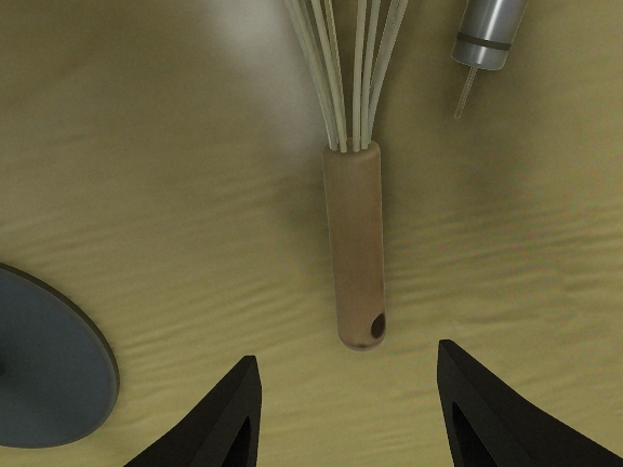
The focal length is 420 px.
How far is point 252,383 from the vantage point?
106mm

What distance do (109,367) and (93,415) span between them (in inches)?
1.74

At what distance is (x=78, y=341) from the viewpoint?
23.2cm

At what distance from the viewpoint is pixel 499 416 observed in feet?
0.23

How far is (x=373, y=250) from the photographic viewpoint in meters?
0.17

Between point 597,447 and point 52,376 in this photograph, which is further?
point 52,376

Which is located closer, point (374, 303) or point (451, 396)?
point (451, 396)

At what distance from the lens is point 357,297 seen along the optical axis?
0.602 feet

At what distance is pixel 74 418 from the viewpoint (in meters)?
0.26

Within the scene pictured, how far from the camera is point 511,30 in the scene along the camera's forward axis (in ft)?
0.46

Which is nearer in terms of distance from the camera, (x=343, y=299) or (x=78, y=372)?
(x=343, y=299)

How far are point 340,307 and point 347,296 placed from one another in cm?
1.0

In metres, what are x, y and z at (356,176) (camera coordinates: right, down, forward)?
(0.017, -0.021, 0.154)

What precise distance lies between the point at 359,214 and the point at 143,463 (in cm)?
11.4

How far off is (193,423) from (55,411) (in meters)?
0.23

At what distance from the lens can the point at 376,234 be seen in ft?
0.56

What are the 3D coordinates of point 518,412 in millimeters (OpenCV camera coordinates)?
(35, 30, 69)
